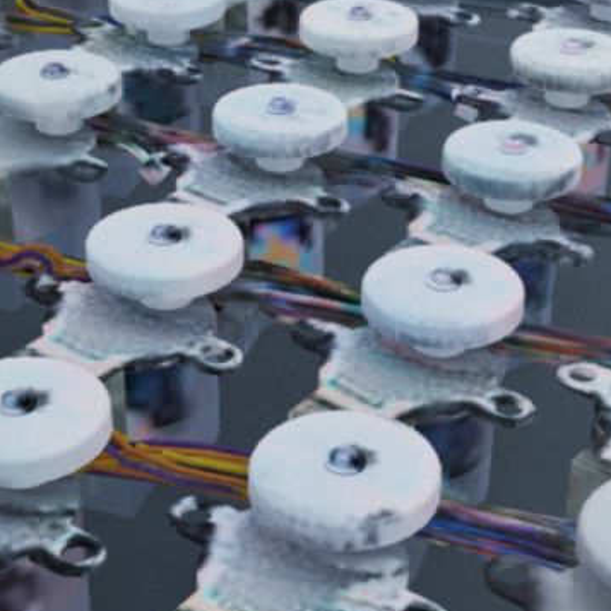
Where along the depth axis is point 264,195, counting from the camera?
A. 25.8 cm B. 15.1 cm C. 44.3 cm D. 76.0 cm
A
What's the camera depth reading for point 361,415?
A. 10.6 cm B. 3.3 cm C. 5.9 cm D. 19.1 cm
D
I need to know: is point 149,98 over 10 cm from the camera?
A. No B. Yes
B
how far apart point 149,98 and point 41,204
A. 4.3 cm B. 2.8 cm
A
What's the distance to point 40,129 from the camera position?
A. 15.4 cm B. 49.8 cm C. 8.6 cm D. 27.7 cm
D
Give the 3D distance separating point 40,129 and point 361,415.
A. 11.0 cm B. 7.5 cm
A
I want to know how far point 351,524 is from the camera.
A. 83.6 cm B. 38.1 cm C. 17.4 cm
C
